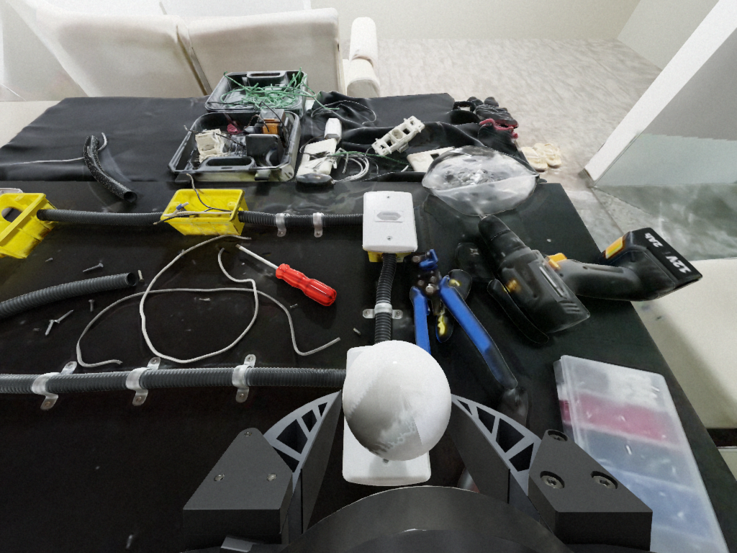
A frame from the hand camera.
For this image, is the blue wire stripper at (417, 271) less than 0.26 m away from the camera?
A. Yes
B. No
B
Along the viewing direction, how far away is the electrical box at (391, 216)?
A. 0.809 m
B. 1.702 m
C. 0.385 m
C
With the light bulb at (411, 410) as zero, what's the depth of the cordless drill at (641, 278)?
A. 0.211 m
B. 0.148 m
A
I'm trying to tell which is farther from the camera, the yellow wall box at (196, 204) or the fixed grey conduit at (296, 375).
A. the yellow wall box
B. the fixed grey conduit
A
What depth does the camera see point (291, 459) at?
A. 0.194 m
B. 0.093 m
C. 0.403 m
B
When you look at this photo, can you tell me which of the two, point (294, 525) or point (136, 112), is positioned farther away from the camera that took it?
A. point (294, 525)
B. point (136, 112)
B
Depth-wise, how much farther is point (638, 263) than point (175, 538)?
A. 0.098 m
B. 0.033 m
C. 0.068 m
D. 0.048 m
A
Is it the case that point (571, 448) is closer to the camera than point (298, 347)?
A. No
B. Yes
B
